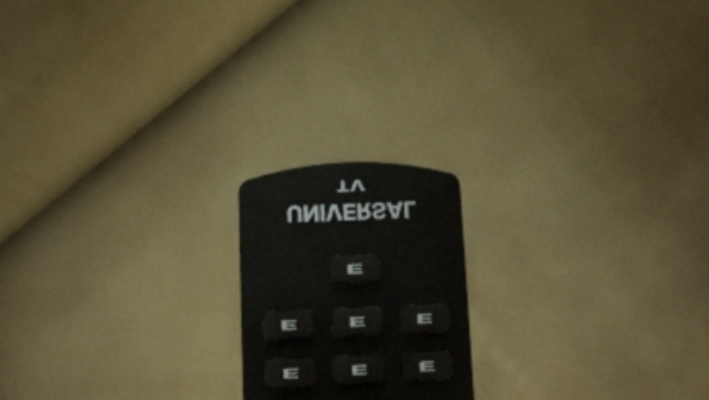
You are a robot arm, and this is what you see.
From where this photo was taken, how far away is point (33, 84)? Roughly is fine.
18 cm
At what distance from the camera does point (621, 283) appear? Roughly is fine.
25 cm
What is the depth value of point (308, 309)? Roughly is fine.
14 cm
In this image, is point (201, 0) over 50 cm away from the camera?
no
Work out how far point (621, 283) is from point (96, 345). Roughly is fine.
21 cm
